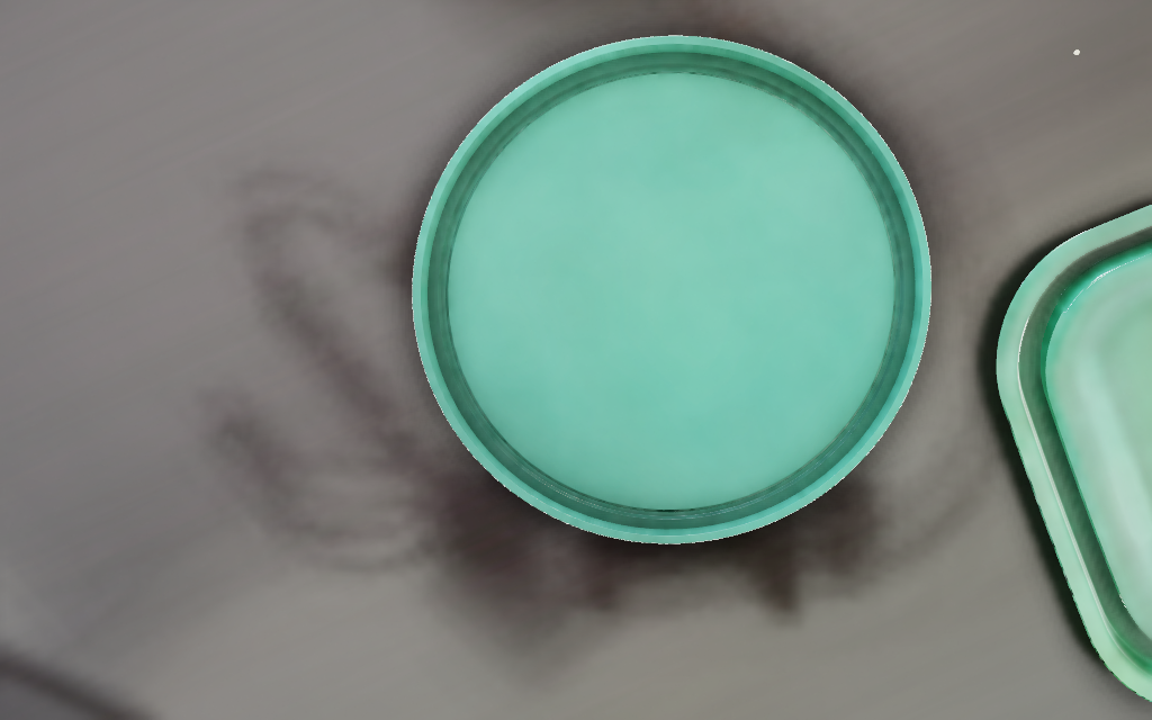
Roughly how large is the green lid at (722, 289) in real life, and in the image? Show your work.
Physical span ≈ 8.9 cm
Endpoints: (411, 289), (931, 289)
Span in pixels = 931 − 411 = 520 px
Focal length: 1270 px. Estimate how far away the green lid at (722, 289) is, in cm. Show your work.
Distance = focal length × physical span ÷ span in pixels = 1270 × 8.9 ÷ 520 = 21.7 cm
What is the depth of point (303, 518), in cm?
22.3
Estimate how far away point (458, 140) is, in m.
0.218
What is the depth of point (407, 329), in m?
0.221
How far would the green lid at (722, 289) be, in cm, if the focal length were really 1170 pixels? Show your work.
Distance = focal length × physical span ÷ span in pixels = 1170 × 8.9 ÷ 520 = 20.0 cm
